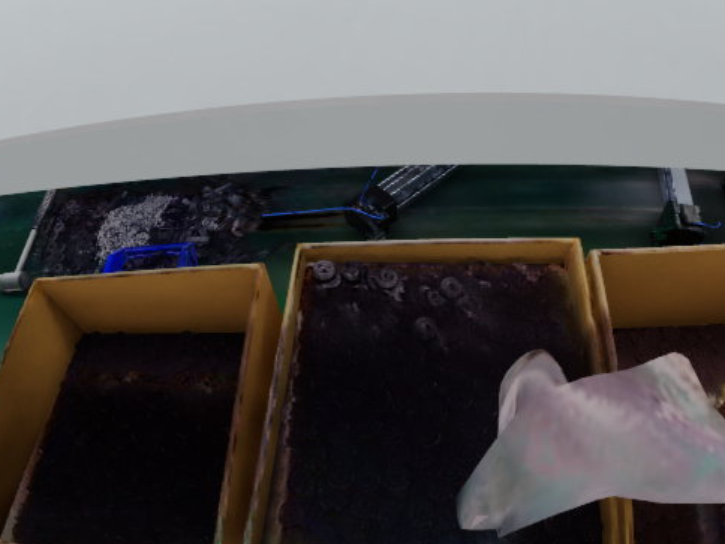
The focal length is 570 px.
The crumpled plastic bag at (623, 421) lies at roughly 36 centimetres from the camera.
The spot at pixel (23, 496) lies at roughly 53 centimetres from the camera.
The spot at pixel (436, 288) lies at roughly 56 centimetres from the camera.
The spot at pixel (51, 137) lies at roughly 18 centimetres from the camera.
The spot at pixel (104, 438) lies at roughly 58 centimetres from the camera.
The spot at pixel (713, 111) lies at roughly 16 centimetres from the camera.
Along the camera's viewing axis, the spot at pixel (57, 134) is 18 centimetres out.
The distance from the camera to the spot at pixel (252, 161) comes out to 19 centimetres.
